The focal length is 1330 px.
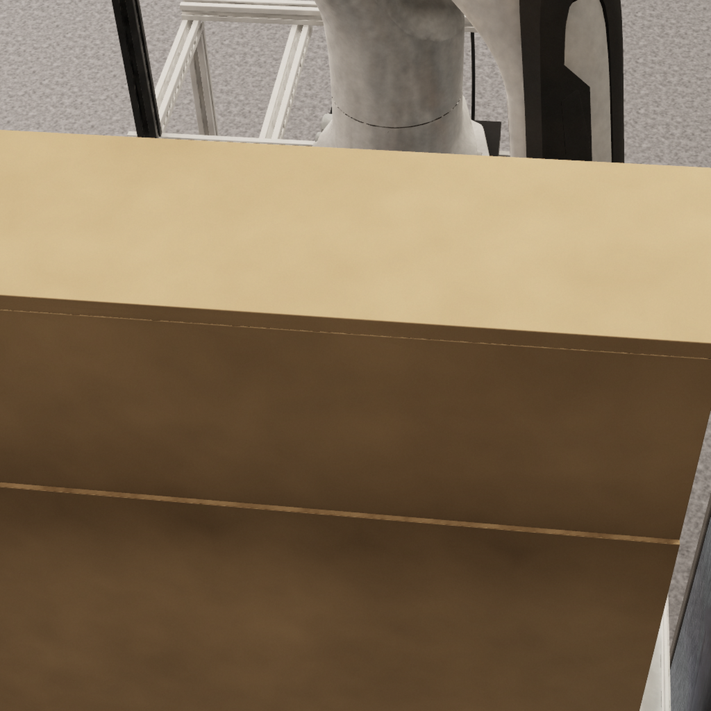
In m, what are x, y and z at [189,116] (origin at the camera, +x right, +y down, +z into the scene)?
(-0.304, -0.440, 2.446)

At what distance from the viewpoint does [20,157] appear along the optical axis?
0.629 meters

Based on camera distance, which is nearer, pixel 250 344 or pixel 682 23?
pixel 250 344

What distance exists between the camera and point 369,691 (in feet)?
2.499

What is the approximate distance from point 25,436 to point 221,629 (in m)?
0.171

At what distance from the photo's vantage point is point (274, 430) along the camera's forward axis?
0.607 m

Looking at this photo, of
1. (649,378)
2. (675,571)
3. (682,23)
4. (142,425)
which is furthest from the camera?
(682,23)

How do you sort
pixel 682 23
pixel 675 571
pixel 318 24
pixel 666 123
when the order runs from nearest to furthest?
1. pixel 318 24
2. pixel 675 571
3. pixel 666 123
4. pixel 682 23

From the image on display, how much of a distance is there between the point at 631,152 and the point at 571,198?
1798 mm

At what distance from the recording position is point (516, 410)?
0.575 meters

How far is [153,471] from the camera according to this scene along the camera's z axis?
2.104 feet

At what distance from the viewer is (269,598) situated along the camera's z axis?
0.704 meters

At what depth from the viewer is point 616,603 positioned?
2.182ft

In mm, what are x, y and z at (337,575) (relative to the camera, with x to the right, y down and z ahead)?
(-9, 112, 680)

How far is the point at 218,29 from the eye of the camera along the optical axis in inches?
103.99

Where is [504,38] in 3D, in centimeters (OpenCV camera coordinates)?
(7.3, -15.5, 64.9)

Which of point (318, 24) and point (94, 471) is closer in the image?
point (94, 471)

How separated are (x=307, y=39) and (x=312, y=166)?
3.084 ft

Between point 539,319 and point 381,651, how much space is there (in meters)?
0.263

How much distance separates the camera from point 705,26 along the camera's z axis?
8.500ft

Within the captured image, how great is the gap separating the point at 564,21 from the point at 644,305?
6.63 inches

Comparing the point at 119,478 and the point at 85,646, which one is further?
the point at 85,646

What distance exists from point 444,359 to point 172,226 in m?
0.137
